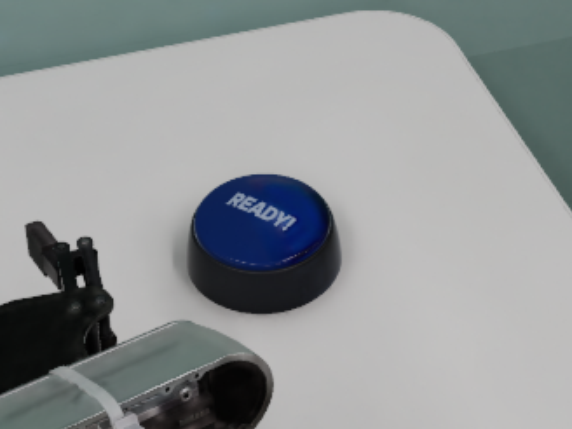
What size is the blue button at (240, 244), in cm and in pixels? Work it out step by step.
True span ≈ 8.4 cm
Edge pixels: (186, 244), (339, 244)
Span in pixels = 339 - 186 = 153 px
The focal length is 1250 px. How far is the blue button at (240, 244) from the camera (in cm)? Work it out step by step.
Depth = focal length * true span / span in pixels = 1250 * 8.4 / 153 = 68.6 cm
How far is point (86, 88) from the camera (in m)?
0.83
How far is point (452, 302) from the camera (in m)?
0.69
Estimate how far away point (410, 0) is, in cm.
90.1
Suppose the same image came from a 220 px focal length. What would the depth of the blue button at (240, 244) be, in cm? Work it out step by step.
Depth = focal length * true span / span in pixels = 220 * 8.4 / 153 = 12.1 cm
